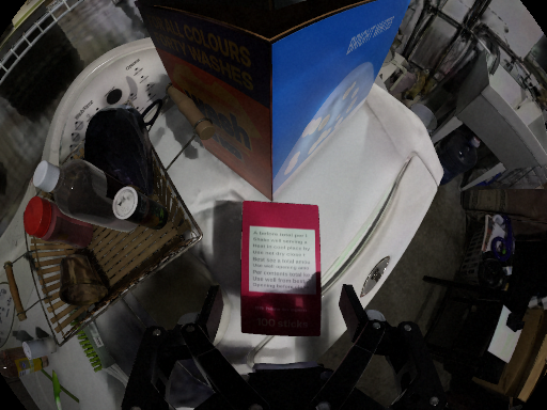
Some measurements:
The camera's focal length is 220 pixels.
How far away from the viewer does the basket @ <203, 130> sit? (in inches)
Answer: Roughly 7.8 in from the viewpoint.
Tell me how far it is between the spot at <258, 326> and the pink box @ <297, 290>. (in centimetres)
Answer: approx 4.4 cm
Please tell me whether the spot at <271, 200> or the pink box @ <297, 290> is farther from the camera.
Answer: The spot at <271, 200>, it's more distant.
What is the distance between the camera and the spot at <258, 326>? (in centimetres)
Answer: About 16.2 cm.
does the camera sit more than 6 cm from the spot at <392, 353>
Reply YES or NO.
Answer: YES
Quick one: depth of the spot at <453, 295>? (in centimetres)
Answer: It's 111.7 cm away.
